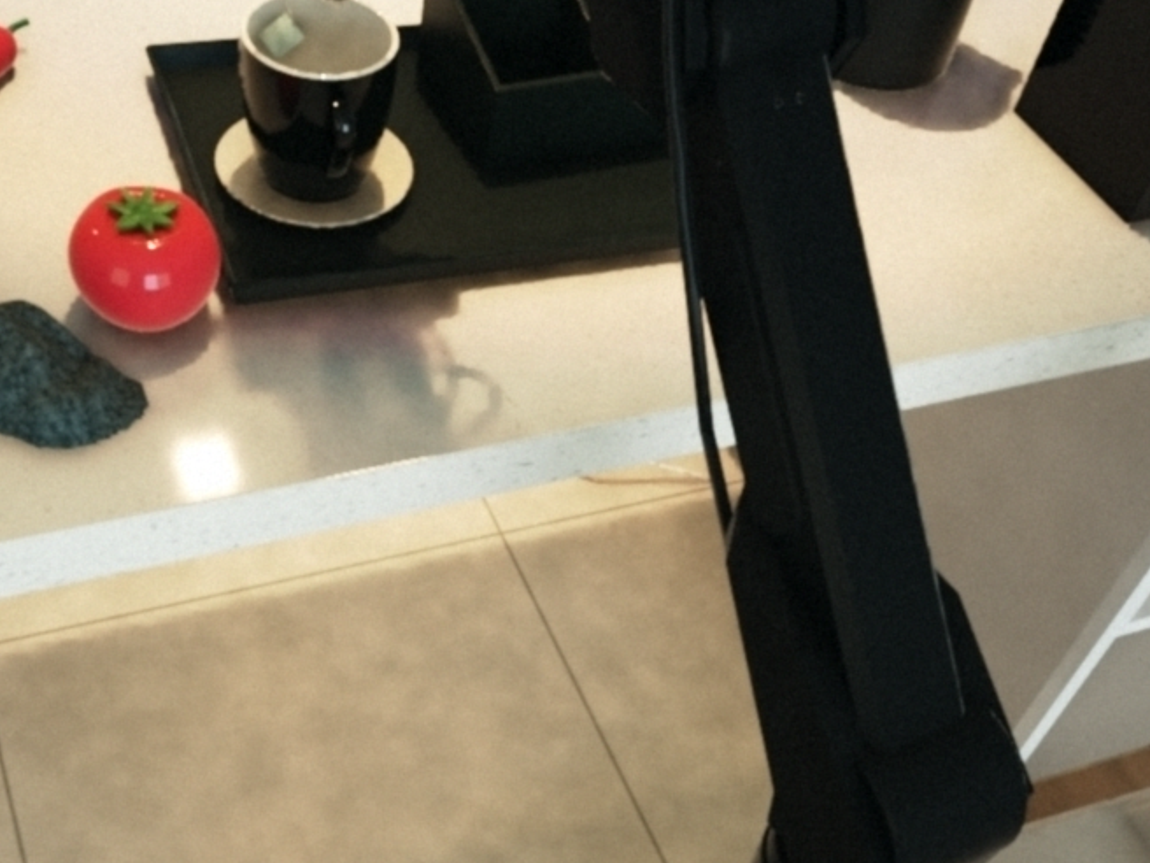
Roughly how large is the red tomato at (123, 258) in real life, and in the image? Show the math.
Physical size ≈ 7.9 cm
Edge pixels: (66, 258), (220, 258)
Apparent size = 220 − 66 = 154 px
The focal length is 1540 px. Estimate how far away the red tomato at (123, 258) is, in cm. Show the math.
Depth = focal length × physical size / apparent size = 1540 × 7.9 / 154 = 79.0 cm
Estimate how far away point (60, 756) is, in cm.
156.7
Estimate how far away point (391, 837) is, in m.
1.557
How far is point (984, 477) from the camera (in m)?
1.472
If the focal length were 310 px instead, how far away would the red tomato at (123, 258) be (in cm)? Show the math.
Depth = focal length × physical size / apparent size = 310 × 7.9 / 154 = 15.9 cm
